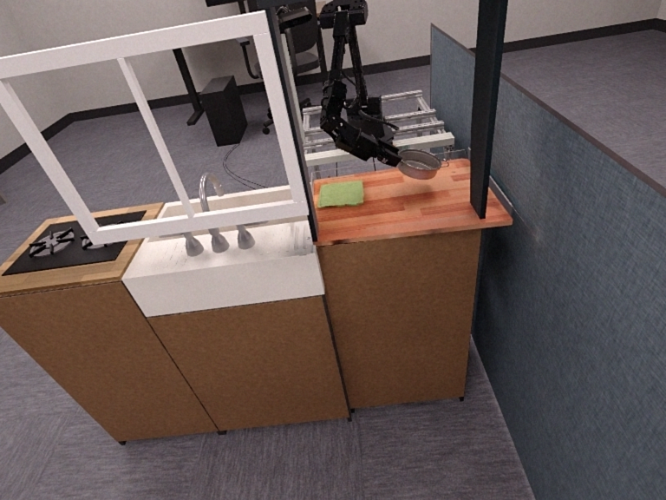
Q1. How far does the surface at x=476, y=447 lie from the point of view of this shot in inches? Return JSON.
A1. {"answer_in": 43.3}

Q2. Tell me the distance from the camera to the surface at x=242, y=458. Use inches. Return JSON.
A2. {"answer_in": 46.1}

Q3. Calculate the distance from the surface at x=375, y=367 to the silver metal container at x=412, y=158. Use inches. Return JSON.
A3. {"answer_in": 22.3}

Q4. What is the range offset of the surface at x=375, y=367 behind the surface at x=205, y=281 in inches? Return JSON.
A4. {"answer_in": 9.7}

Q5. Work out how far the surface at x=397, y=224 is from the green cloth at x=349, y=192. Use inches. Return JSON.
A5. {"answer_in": 6.8}

